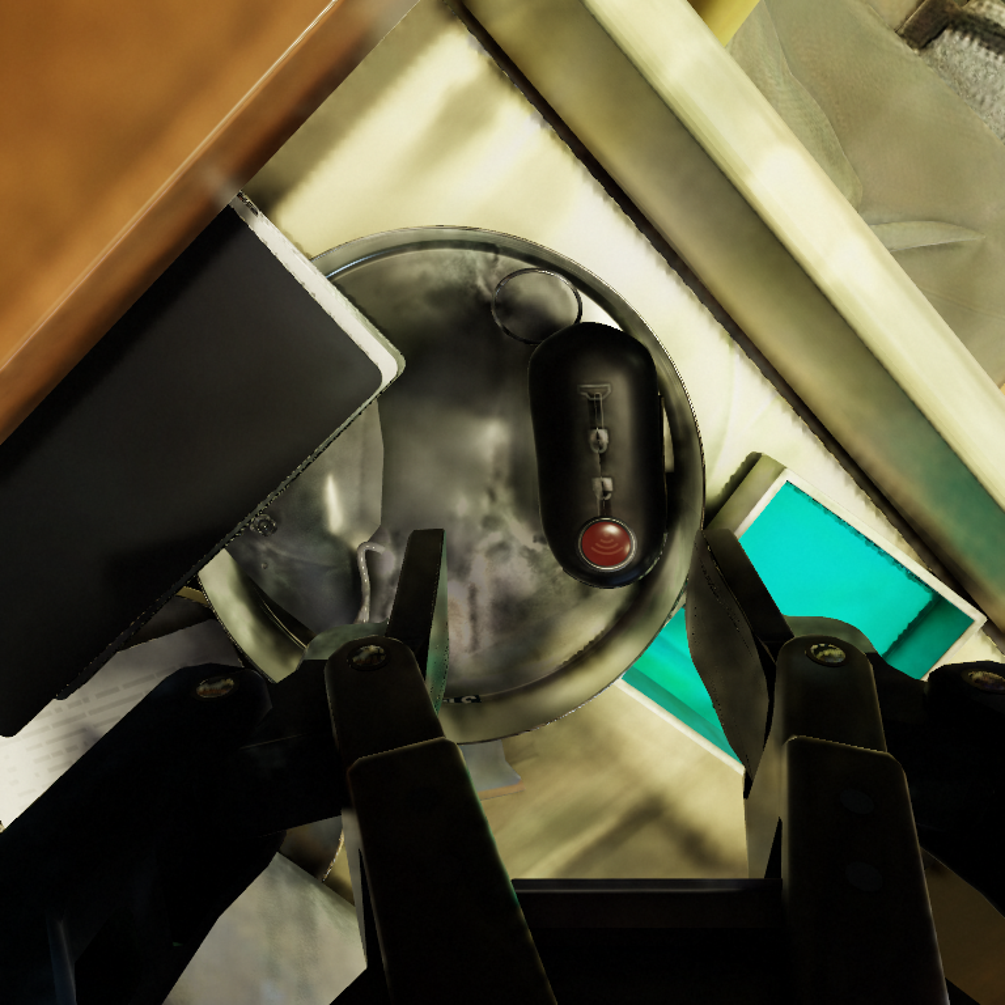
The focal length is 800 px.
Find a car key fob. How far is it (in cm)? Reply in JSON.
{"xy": [590, 486], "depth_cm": 19.4}
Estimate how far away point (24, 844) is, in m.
0.077
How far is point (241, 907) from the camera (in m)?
0.207
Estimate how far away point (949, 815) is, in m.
0.103
